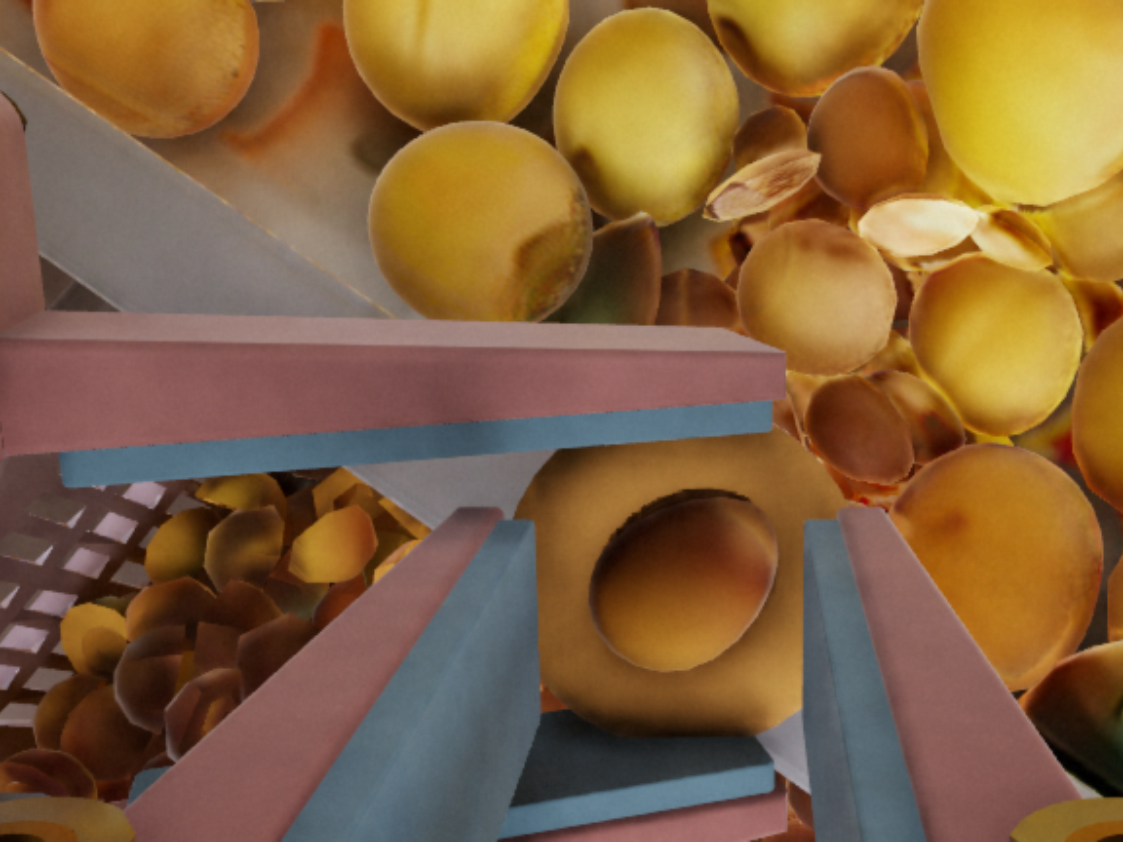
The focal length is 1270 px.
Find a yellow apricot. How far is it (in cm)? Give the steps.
Pixel: (468, 227)
Edges: (368, 222), (592, 222)
Span in the image = 592 - 368 = 224 px
Actual span: about 3.7 cm
Distance = focal length * actual span / span in the image = 1270 * 3.7 / 224 = 21.0 cm
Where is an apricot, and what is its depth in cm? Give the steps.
Pixel: (640, 100)
Edges: (553, 116), (738, 116)
Span in the image = 738 - 553 = 185 px
Actual span: about 3.2 cm
Distance = focal length * actual span / span in the image = 1270 * 3.2 / 185 = 22.0 cm
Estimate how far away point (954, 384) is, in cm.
20.5
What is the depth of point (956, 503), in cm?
19.4
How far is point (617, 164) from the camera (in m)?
0.213
